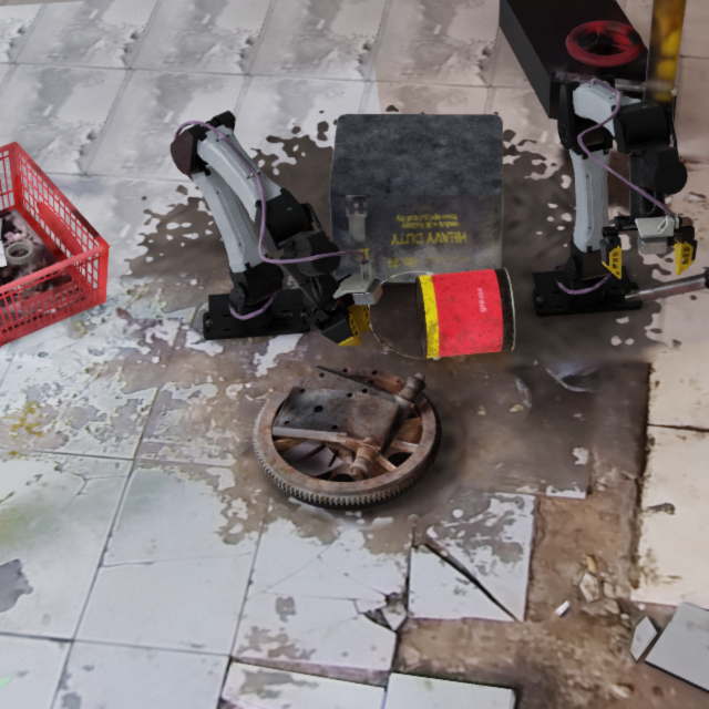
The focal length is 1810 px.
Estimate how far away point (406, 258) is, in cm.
340.6
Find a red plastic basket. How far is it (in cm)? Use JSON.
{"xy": [73, 244], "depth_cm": 347.9}
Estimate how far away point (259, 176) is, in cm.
310.4
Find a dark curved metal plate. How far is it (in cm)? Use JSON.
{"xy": [316, 462], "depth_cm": 305.4}
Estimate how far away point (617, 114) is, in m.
2.92
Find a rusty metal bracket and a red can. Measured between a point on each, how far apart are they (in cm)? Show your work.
Rusty metal bracket: pixel (363, 410), depth ~ 308.3 cm
Red can: pixel (475, 319), depth ~ 319.5 cm
Gap across the image ~ 25.3 cm
Depth gap = 319.5 - 308.3 = 11.2 cm
Total distance = sqrt(gap across the image**2 + depth gap**2) = sqrt(25.3**2 + 11.2**2) = 27.7 cm
